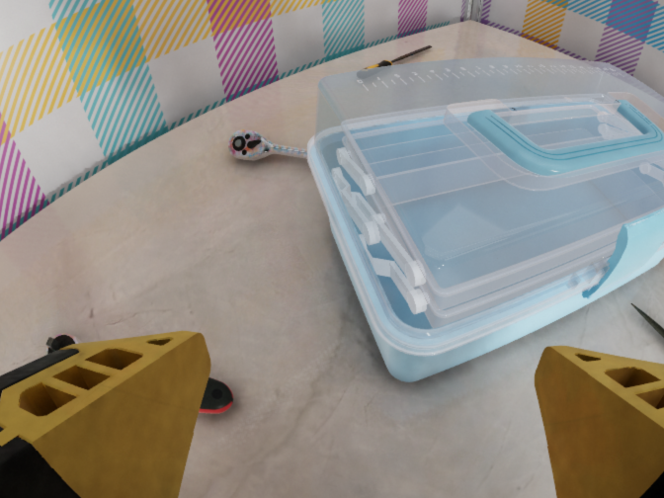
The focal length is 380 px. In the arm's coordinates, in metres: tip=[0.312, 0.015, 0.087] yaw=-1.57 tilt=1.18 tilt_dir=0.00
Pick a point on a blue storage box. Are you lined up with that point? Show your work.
Blue storage box: pixel (487, 202)
Going straight down, the gripper lands at: (369, 439)
Error right in the picture: about 0.038 m
Error up in the picture: about 0.055 m
Picture right, in the arm's axes = (cos(yaw), sin(yaw)) = (cos(-1.57), sin(-1.57)) = (0.001, -1.000)
Picture up, in the arm's axes = (-sin(yaw), cos(yaw)) = (1.000, 0.001)
Move = error right * picture right + error up * picture up = 0.038 * (0.001, -1.000) + 0.055 * (1.000, 0.001) = (0.055, -0.038) m
New position = tip + move = (0.312, 0.015) + (0.055, -0.038) = (0.367, -0.023) m
Length of the move = sqrt(0.055^2 + (-0.038)^2) = 0.067 m
Lined up (within 0.02 m)? 0.067 >= 0.02, so no
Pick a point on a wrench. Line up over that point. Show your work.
Wrench: pixel (243, 145)
Going straight down, the gripper lands at: (369, 439)
Error right in the picture: about -0.123 m
Error up in the picture: about 0.230 m
Picture right, in the arm's axes = (cos(yaw), sin(yaw)) = (cos(-1.57), sin(-1.57)) = (0.001, -1.000)
Picture up, in the arm's axes = (-sin(yaw), cos(yaw)) = (1.000, 0.001)
Move = error right * picture right + error up * picture up = -0.123 * (0.001, -1.000) + 0.230 * (1.000, 0.001) = (0.230, 0.123) m
New position = tip + move = (0.312, 0.015) + (0.230, 0.123) = (0.542, 0.138) m
Length of the move = sqrt(0.230^2 + 0.123^2) = 0.261 m
Lined up before the move (within 0.02 m)? 0.261 >= 0.02, so no
